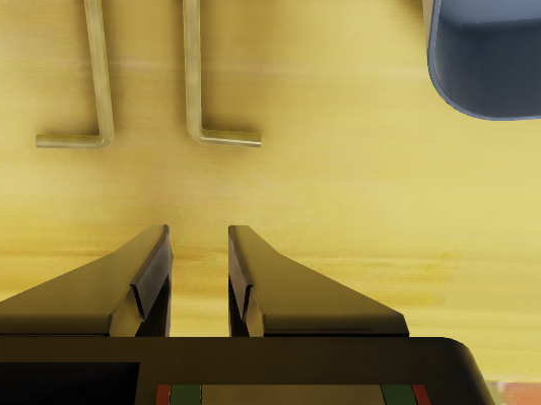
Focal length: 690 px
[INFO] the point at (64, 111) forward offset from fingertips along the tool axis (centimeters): 8.5
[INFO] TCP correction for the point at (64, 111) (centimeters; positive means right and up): [-5.1, 0.3]
